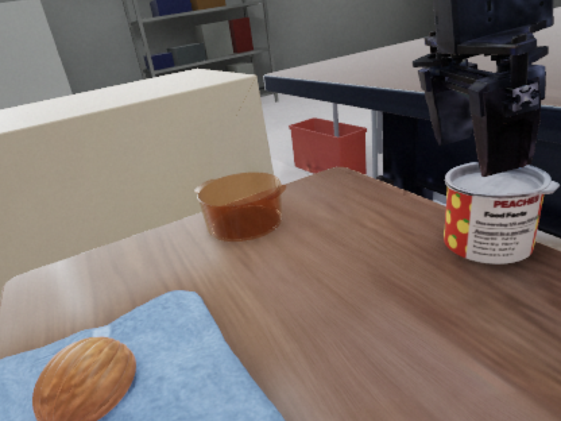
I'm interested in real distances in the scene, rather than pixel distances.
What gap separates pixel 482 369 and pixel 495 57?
164 millimetres

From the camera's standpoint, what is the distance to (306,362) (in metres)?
0.240

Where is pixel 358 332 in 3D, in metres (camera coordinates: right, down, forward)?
(0.049, 0.078, 0.258)

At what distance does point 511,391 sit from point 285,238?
0.693 ft

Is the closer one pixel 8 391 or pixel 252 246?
pixel 8 391

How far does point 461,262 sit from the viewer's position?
0.312m

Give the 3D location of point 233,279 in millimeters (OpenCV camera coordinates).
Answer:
(-39, 57, 324)

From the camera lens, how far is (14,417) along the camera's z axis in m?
0.212

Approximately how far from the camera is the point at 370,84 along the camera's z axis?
43.4 centimetres

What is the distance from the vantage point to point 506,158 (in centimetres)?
21.7

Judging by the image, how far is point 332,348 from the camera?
0.813 feet

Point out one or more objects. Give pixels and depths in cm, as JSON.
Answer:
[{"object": "translucent bowl", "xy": [246, 213], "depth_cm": 36.2}, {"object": "peach can", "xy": [517, 221], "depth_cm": 28.7}]

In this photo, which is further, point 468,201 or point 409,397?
point 468,201

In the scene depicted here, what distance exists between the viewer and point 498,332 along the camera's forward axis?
0.247 metres

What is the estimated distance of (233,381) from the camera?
217 mm

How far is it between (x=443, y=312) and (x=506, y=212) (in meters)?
0.083

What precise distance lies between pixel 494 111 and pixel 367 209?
8.63 inches

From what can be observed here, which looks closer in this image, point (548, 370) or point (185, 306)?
point (548, 370)
